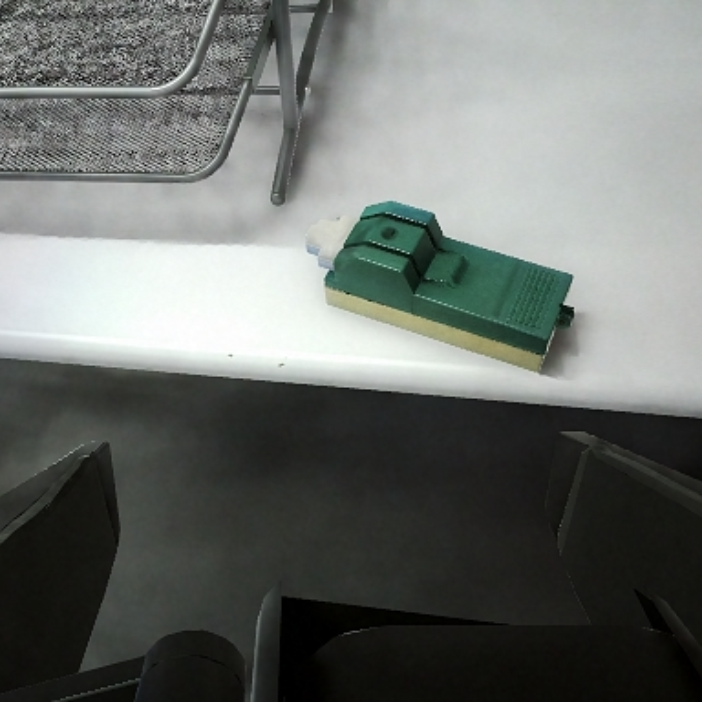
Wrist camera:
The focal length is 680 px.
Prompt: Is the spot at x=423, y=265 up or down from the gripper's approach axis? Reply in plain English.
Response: For pointing at the spot at x=423, y=265, the required vertical shift in the gripper's own frame is down.

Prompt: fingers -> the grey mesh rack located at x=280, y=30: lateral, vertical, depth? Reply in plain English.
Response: The hand-frame displacement from the fingertips to the grey mesh rack located at x=280, y=30 is 0.4 in left, 4.1 in up and 13.0 in forward.

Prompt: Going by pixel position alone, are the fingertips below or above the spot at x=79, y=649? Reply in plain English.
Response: In the camera image, the fingertips are above the spot at x=79, y=649.

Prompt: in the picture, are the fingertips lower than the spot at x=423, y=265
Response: Yes.

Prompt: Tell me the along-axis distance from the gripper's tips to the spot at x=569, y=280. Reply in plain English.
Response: In the gripper's forward direction, the gap from the tips to the spot at x=569, y=280 measures 8.2 in.

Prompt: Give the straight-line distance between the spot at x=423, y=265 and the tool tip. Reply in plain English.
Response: Straight-line range from the fingertips to the spot at x=423, y=265: 9.0 in.

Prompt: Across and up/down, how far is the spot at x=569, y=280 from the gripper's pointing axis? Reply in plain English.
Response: To line the gripper up with the spot at x=569, y=280 in its own frame, it should move 5.2 in right and 0.6 in down.

